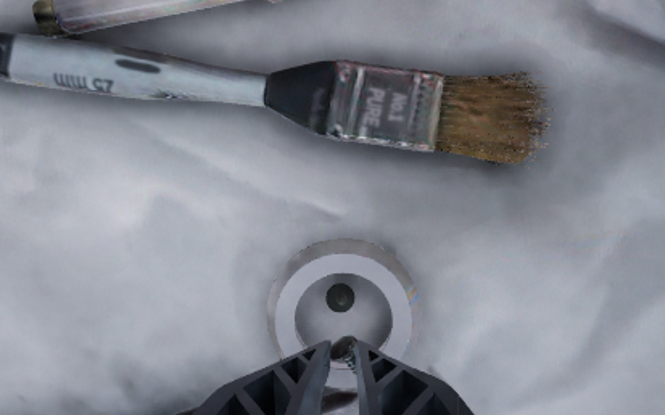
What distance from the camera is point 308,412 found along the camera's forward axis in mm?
89

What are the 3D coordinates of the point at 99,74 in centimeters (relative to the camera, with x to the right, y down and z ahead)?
(-6.9, -4.0, 14.8)

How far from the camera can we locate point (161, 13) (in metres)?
0.148

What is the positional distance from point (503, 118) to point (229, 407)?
4.25 inches

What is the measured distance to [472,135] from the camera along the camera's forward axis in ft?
0.462

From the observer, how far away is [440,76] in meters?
0.143

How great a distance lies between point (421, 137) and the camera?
0.464 ft

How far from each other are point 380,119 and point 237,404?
0.292 ft

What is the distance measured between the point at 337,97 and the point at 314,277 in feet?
0.180

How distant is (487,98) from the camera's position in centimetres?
14.1

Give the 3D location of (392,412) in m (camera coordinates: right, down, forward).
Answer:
(0.012, 0.040, 0.092)

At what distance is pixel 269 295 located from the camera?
154 millimetres

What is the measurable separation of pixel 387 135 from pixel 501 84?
3.8 centimetres

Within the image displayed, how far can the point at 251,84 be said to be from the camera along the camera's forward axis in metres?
0.146

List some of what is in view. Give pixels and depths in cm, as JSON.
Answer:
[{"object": "slim whitish screwdriver", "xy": [57, 18], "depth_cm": 14.6}, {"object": "white tape roll", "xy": [367, 264], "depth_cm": 14.5}, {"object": "paint brush", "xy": [400, 113], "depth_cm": 14.2}]
